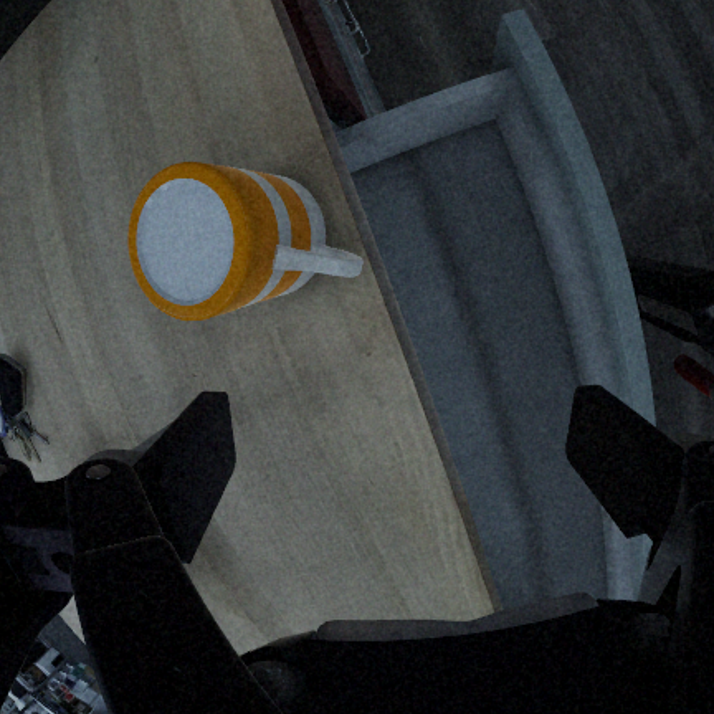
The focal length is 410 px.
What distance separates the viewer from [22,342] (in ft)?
1.057

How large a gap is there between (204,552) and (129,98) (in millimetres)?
380

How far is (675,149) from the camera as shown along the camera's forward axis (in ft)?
2.553

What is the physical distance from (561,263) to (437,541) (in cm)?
23.0

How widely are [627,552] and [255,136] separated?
0.472 meters

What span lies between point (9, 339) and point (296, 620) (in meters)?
0.406

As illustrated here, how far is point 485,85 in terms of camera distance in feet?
0.741

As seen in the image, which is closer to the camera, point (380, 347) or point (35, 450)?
point (380, 347)

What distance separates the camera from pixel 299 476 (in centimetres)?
27.4

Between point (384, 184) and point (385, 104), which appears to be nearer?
point (384, 184)

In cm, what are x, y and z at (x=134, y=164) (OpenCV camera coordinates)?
(-15.8, -12.9, 23.4)

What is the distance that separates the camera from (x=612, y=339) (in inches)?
9.97

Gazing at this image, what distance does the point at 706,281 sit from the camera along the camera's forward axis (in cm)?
33.1

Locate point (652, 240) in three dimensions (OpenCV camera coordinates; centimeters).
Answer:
(80.8, -28.5, 87.8)

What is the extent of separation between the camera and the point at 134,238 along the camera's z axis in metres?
0.155

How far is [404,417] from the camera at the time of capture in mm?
242

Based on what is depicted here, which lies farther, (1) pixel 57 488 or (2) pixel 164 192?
(2) pixel 164 192

